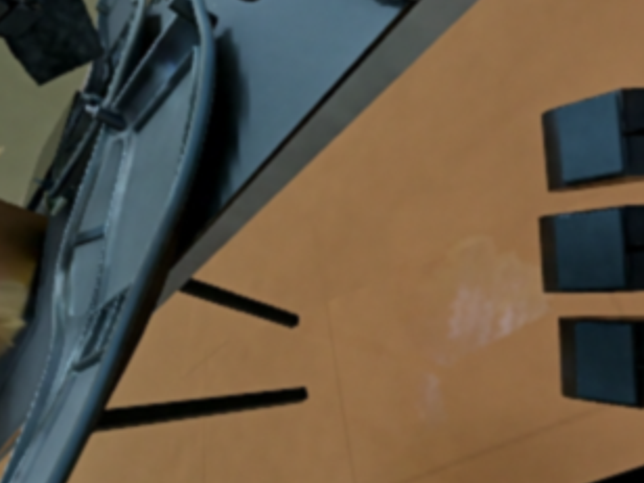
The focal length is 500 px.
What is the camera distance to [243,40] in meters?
0.260

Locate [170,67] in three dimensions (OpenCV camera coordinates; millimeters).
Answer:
(-92, -103, 310)

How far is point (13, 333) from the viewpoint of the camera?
0.427 meters

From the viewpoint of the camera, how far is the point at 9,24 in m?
0.393

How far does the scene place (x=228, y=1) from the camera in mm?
306

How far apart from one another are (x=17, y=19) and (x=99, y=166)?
0.495 ft

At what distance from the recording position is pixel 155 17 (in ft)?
1.560

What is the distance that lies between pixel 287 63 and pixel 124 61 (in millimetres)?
244

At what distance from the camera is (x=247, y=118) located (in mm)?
220

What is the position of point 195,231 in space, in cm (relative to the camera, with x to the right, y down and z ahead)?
(-5.6, -0.4, 22.1)

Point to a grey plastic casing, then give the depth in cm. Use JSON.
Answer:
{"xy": [76, 379], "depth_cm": 25.1}

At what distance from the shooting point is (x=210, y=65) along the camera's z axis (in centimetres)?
21.7

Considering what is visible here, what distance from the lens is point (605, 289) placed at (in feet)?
0.474
